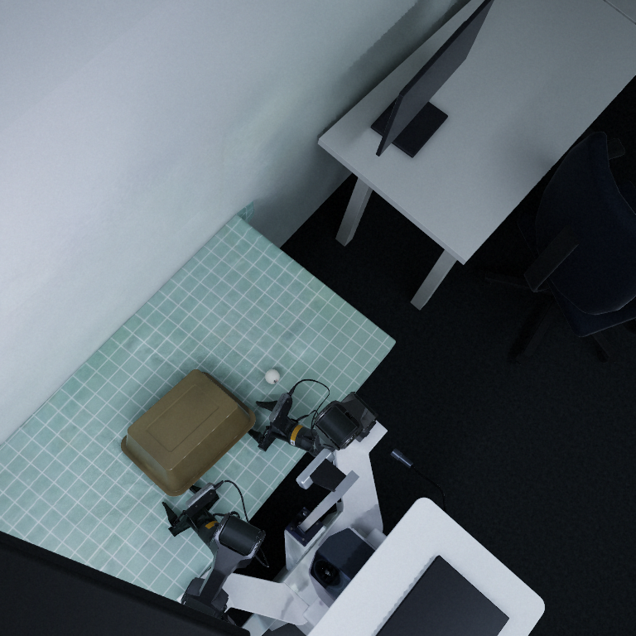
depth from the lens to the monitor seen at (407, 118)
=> 2.48 m
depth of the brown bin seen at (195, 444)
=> 2.08 m
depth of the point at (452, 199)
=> 2.62 m
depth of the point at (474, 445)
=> 3.10 m
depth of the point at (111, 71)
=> 1.38 m
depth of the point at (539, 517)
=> 3.04 m
